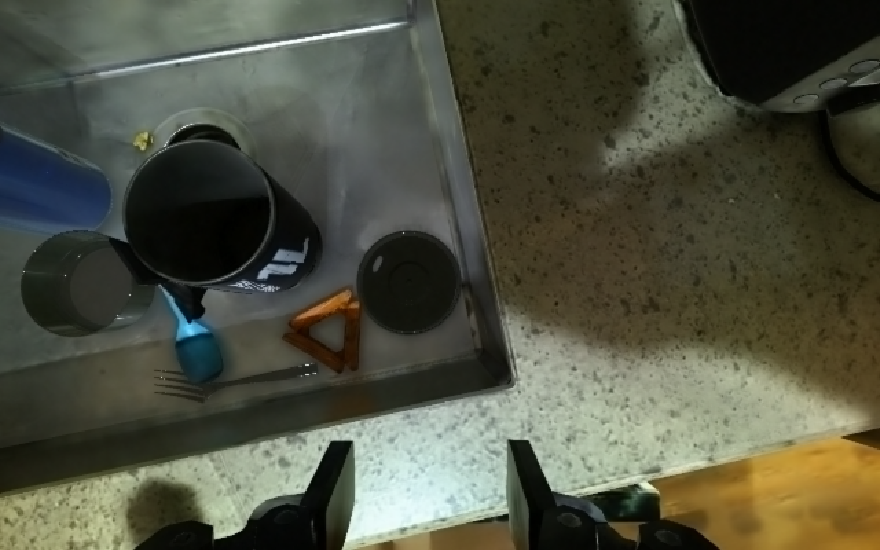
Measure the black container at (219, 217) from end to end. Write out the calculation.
True span ≈ 14.2 cm
Edges: (137, 168), (273, 293)
Span in pixels = √((273 - 137)² + (293 - 168)²) = 185 px
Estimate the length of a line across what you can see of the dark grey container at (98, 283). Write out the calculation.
True span ≈ 10.8 cm
Edges: (41, 244), (119, 329)
Span in pixels = √((119 - 41)² + (329 - 244)²) = 115 px
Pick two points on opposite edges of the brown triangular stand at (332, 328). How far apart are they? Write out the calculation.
True span ≈ 7.4 cm
Edges: (315, 358), (351, 297)
Span in pixels = √((351 - 315)² + (358 - 297)²) = 71 px
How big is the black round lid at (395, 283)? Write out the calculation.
True span ≈ 11.1 cm
Edges: (356, 283), (461, 283)
Span in pixels = 461 - 356 = 105 px
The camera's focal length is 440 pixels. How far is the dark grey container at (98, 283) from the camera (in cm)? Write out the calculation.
Depth = focal length × true span / span in pixels = 440 × 10.8 / 115 = 41.3 cm
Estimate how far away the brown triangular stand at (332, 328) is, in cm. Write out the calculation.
Depth = focal length × true span / span in pixels = 440 × 7.4 / 71 = 45.9 cm
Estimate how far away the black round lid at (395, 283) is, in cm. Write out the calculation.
Depth = focal length × true span / span in pixels = 440 × 11.1 / 105 = 46.5 cm
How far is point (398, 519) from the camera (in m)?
0.312
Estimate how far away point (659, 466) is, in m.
0.322
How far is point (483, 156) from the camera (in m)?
0.334
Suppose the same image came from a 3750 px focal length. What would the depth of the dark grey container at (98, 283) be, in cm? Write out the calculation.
Depth = focal length × true span / span in pixels = 3750 × 10.8 / 115 = 352.2 cm
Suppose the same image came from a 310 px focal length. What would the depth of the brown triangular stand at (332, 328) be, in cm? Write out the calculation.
Depth = focal length × true span / span in pixels = 310 × 7.4 / 71 = 32.3 cm
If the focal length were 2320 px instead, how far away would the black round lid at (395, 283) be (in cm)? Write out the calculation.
Depth = focal length × true span / span in pixels = 2320 × 11.1 / 105 = 245.3 cm
